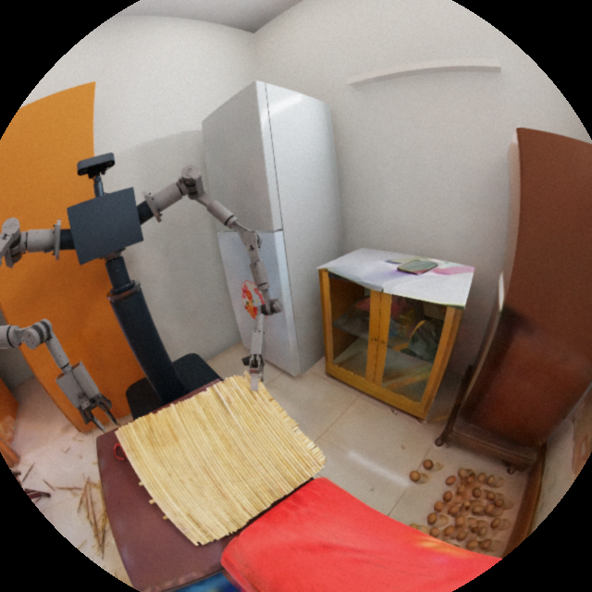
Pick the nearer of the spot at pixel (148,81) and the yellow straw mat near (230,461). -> The yellow straw mat near (230,461)
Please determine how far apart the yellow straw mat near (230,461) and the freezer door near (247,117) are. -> 50.7 inches
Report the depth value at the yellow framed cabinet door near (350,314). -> 41.2 inches
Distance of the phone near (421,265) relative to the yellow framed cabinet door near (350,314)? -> 15.8 inches
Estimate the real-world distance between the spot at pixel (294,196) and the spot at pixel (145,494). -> 51.1 inches
